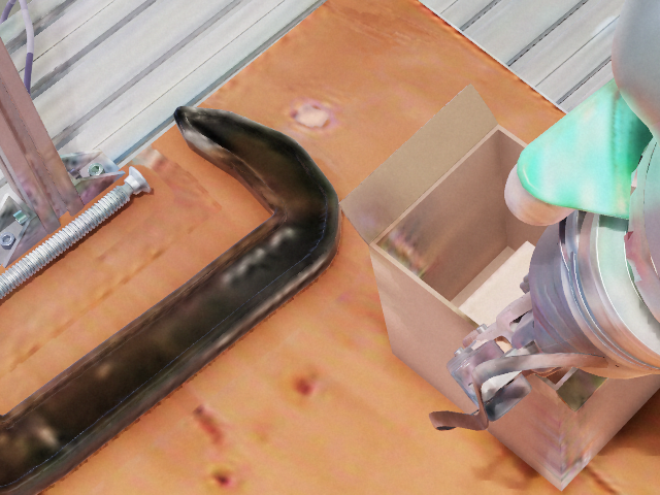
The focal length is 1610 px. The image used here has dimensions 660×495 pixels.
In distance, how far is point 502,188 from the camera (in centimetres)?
91.5

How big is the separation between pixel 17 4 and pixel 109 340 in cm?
127.6

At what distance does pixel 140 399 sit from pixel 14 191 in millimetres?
170

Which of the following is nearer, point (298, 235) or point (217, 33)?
point (298, 235)

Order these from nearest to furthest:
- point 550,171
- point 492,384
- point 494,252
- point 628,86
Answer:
point 628,86, point 550,171, point 492,384, point 494,252

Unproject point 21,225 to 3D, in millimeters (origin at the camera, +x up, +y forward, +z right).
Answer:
(14, 1017, -195)

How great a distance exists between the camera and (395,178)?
0.846 m

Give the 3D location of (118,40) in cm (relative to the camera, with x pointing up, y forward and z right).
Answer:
(14.2, 110.5, -14.5)

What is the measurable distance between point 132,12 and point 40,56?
7.0 cm

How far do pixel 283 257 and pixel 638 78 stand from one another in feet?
1.851

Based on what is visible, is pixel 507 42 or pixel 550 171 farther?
pixel 507 42

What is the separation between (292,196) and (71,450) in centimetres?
20.5

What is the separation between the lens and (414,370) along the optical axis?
3.074ft

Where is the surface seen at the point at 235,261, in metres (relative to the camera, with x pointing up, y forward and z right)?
(-0.008, 0.974, -0.057)

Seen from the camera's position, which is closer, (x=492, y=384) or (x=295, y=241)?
(x=492, y=384)

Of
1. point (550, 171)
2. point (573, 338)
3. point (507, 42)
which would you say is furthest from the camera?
point (507, 42)

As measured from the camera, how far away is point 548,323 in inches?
25.09

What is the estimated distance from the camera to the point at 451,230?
0.897 metres

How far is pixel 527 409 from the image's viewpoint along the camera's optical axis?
83.3 centimetres

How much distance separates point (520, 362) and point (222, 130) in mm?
460

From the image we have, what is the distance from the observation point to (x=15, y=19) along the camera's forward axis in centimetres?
112.8

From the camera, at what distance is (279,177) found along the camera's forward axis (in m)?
1.001

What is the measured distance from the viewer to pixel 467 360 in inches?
26.32
